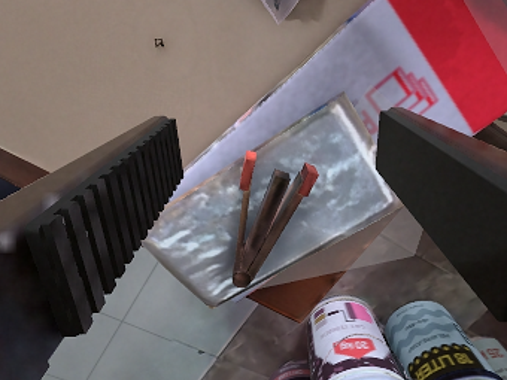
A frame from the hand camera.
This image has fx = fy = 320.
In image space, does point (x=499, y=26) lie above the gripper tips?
yes

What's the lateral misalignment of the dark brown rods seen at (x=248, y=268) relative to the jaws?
1.8 centimeters to the left

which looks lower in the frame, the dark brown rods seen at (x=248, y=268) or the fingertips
the dark brown rods seen at (x=248, y=268)

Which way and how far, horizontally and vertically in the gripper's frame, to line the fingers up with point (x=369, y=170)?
6.2 centimeters to the right / 4.8 centimeters down

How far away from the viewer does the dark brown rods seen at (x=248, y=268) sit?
approx. 21.1 centimeters

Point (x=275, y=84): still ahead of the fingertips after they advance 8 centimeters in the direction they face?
yes

